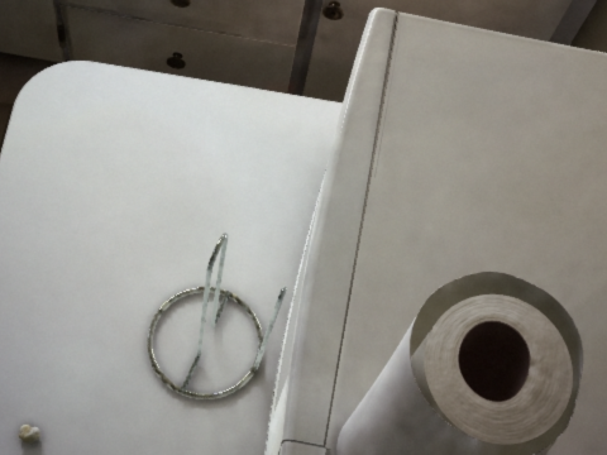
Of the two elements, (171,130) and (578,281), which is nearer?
(578,281)

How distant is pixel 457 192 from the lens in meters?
0.961

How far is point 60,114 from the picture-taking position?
1.297m

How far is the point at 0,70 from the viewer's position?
2.159 metres

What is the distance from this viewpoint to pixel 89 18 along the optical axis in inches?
76.53

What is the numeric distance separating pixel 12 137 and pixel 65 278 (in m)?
0.192

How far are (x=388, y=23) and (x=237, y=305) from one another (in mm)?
379

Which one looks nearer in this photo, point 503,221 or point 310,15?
point 503,221

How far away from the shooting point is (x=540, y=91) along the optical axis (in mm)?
1012

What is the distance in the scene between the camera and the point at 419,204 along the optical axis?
37.53 inches

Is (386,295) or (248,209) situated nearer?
(386,295)

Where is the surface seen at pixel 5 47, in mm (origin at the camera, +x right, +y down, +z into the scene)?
(-572, -346, 2074)

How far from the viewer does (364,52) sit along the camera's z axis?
1013 millimetres

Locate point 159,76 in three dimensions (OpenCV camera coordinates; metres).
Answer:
(-0.177, -0.186, 1.333)

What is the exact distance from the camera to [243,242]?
125.8cm

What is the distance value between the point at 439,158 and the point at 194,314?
380mm

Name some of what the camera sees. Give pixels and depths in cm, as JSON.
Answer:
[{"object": "silver kitchen paper stand", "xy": [238, 386], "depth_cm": 118.3}]

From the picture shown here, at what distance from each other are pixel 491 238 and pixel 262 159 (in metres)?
0.426
